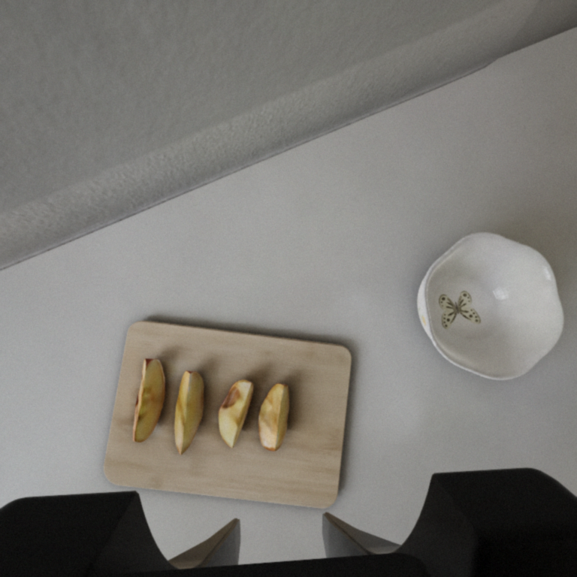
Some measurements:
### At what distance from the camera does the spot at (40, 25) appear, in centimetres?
Somewhere near 12.2 centimetres.

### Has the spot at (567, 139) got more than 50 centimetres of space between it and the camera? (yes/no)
No

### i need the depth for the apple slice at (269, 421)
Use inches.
9.8 inches.

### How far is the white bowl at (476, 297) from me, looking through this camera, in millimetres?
It's about 281 millimetres away.

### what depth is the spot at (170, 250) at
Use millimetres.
Somewhere near 282 millimetres.

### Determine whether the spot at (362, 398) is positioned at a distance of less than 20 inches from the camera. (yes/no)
Yes

